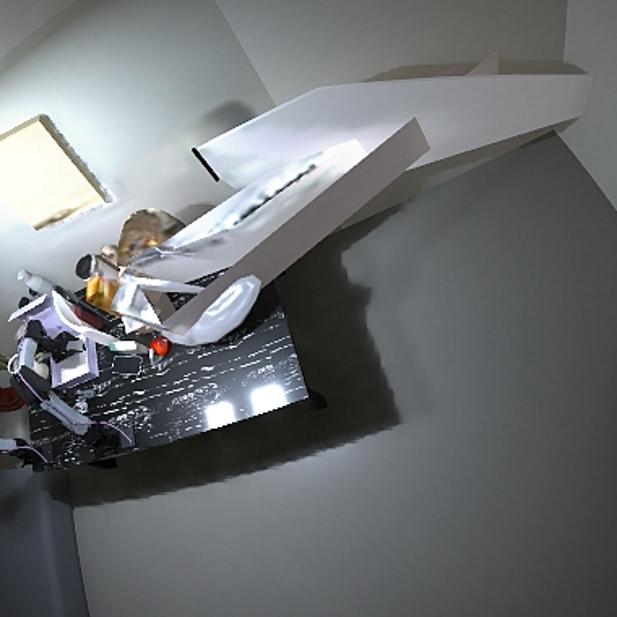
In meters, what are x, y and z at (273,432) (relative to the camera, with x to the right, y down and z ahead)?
(-0.141, 0.534, 1.874)

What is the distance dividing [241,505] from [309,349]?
74.7 cm

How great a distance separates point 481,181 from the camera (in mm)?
1939

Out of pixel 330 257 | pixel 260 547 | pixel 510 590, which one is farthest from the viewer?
pixel 330 257

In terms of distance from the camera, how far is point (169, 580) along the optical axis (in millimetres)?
1759

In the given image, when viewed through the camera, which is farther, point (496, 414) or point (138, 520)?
point (138, 520)

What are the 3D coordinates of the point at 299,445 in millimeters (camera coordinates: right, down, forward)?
(-30, 575, 1821)

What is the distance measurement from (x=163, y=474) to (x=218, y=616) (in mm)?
719

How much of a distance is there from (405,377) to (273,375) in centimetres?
59.3

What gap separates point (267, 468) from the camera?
5.995 feet

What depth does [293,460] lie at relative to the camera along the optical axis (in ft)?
5.930

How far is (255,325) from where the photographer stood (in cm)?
155.5

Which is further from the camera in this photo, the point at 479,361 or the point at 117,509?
the point at 117,509

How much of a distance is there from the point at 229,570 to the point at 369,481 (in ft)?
2.368

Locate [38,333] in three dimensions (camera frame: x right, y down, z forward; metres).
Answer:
(-1.013, 0.130, 1.485)

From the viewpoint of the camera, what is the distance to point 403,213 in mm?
2019

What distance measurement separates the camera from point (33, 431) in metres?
1.712

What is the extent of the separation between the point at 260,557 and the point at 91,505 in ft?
3.134

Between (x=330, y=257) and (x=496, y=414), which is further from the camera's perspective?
(x=330, y=257)

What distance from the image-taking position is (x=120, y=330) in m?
1.738

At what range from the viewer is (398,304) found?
1890 mm

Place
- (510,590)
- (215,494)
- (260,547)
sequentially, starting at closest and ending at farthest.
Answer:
1. (510,590)
2. (260,547)
3. (215,494)

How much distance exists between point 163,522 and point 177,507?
0.371 ft
